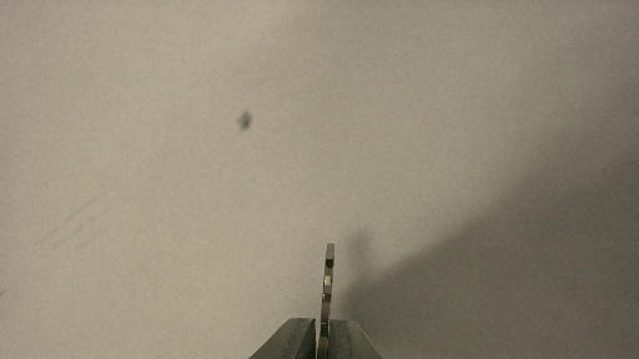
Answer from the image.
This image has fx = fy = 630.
- spatial distance the point at (322, 324) to the key at pixel (326, 294): 7 millimeters
- proximity winner the key at pixel (326, 294) vs the point at (296, 355): the point at (296, 355)
- depth to the point at (281, 337): 127 millimeters
- the point at (295, 319) depth value: 142 millimeters
- camera range to the point at (326, 314): 145 millimeters
